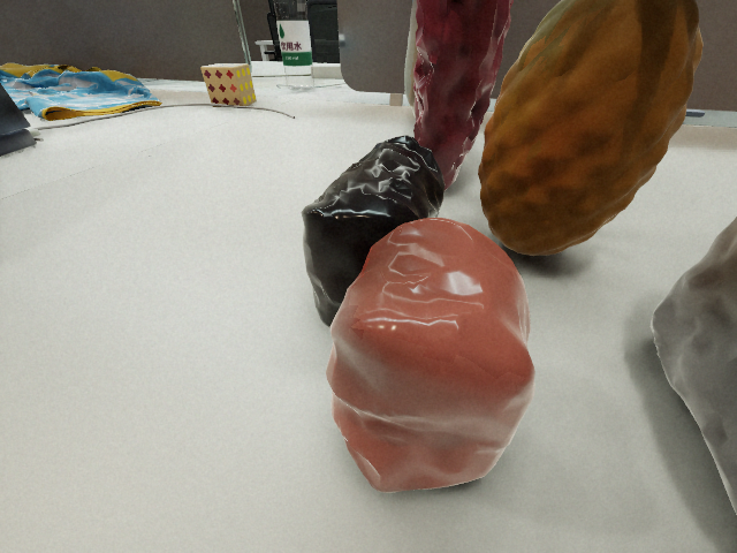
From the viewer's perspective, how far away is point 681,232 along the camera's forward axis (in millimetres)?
197

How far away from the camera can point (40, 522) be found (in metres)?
0.083

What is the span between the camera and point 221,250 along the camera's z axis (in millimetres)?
183

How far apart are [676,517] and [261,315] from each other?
157 mm

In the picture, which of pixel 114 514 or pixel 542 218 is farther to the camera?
pixel 542 218

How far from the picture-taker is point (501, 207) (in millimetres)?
148

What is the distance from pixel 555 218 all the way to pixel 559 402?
7.9 centimetres

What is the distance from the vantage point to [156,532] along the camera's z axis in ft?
0.265

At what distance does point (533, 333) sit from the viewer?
0.133 meters

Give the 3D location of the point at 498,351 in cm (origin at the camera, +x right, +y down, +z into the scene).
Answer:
(2.2, 1.3, 5.1)

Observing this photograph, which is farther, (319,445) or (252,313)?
(252,313)

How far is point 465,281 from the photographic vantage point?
0.205 feet

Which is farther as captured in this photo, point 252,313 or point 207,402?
point 252,313

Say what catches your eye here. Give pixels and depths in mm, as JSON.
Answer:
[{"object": "plastic bottle", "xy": [286, 9], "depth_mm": 556}, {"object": "pineapple", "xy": [540, 150], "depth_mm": 120}, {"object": "wooden cube", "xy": [226, 86], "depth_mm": 490}, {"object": "blue jersey", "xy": [71, 88], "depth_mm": 611}]

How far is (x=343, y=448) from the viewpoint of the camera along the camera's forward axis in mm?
97

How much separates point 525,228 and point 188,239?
201 millimetres

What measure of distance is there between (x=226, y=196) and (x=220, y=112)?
34.2 centimetres

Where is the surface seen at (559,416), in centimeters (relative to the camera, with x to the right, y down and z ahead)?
(6.7, 4.9, 10.4)
